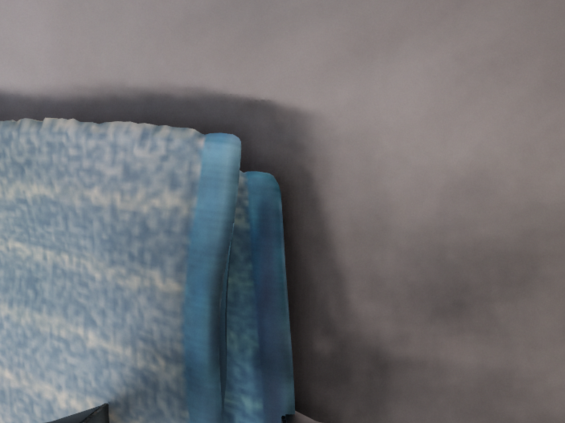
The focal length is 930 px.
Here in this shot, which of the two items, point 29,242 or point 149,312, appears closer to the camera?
point 149,312

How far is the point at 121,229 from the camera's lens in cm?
18.6

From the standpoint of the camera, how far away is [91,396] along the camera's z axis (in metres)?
0.201

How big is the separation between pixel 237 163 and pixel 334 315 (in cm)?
4.0

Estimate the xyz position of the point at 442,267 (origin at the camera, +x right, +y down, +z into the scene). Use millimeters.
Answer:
(30, 11, 175)

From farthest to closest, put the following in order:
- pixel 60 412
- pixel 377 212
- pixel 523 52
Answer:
pixel 60 412 → pixel 377 212 → pixel 523 52

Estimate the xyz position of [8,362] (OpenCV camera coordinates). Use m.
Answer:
(-0.064, 0.035, 0.215)

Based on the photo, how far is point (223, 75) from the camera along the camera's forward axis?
0.194 meters

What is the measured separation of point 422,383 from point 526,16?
0.072 metres

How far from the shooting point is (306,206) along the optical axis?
0.619 ft

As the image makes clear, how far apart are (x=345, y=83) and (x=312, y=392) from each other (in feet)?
0.214

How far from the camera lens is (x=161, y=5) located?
0.200m

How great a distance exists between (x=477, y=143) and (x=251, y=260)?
4.9 cm

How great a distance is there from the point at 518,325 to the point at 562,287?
0.011 meters

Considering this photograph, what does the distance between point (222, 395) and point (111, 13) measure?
0.087 m

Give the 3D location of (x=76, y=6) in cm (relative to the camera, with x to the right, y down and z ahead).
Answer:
(-4.7, -4.7, 21.3)

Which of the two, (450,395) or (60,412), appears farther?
(60,412)

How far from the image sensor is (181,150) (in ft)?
0.576

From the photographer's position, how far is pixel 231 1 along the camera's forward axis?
7.47 inches

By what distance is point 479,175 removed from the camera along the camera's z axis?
6.60 inches

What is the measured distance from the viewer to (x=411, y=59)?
0.171 m

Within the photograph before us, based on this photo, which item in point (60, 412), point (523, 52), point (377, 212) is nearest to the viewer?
point (523, 52)

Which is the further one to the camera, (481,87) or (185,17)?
(185,17)
